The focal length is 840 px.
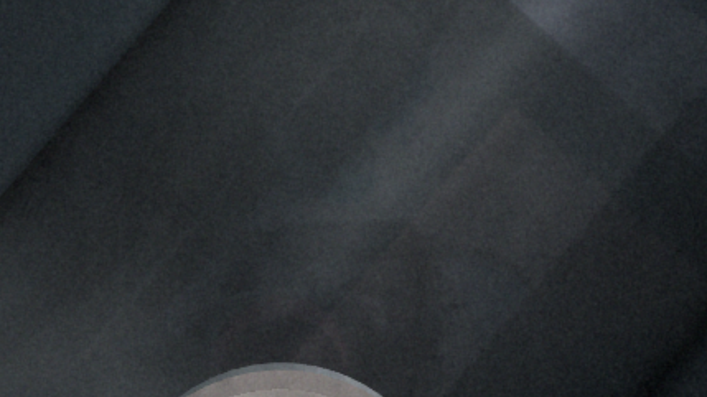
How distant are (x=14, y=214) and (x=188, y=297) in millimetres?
54

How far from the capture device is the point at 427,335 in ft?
0.79

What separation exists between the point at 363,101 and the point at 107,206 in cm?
7.8

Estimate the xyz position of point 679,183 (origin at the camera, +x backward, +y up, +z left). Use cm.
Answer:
(-24.8, 0.4, -9.3)

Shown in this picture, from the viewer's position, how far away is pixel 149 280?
0.766 feet

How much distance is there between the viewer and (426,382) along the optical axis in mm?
239

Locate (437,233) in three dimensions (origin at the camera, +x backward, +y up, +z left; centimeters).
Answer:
(-24.1, -1.0, -2.4)

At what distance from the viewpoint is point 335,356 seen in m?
0.24

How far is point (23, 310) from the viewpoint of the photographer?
230mm

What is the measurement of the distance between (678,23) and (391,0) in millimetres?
83

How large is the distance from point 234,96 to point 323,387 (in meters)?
0.13

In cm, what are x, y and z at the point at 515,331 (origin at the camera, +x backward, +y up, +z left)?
(-24.1, -3.8, -4.6)

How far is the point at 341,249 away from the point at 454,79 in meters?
0.06

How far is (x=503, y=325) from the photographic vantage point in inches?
9.50

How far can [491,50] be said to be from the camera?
245mm

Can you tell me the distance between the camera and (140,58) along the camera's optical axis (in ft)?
0.78

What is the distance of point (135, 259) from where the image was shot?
23.3 centimetres
